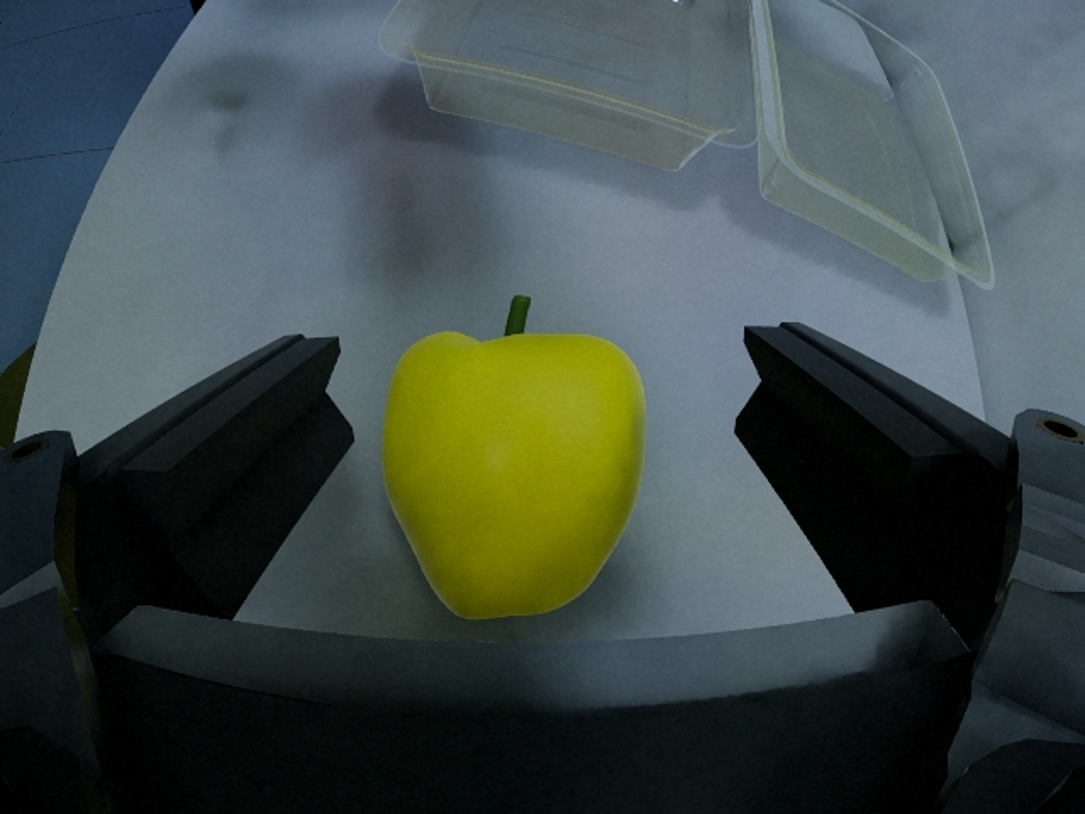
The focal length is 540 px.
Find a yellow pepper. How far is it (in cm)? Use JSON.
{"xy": [538, 424], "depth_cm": 12.8}
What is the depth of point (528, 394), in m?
0.129
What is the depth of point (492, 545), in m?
0.130
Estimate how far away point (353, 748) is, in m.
0.020
